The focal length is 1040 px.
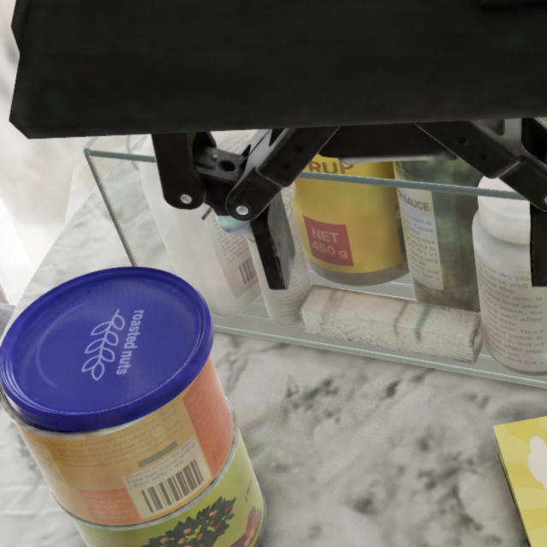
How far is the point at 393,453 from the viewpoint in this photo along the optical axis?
0.50 metres

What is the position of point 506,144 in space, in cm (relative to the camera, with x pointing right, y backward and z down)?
(6.9, -30.7, -3.8)

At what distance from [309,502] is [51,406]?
6.03 inches

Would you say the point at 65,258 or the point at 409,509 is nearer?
the point at 409,509

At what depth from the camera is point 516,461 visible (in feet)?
1.50

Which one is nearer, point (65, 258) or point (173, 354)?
point (173, 354)

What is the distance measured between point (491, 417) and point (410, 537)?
0.254 feet

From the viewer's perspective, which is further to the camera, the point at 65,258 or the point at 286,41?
the point at 65,258

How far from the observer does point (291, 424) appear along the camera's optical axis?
529 millimetres

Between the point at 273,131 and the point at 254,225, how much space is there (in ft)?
0.12

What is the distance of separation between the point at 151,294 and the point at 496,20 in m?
0.27

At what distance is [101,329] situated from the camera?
419 mm

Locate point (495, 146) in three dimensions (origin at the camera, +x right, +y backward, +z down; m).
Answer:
(0.065, -0.304, -0.037)

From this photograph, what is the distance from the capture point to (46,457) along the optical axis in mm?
403

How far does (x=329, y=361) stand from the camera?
1.824 ft

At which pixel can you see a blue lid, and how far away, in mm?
(119, 345), 410 mm

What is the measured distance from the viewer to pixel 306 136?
0.31 meters

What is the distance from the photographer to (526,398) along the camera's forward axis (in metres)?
0.51
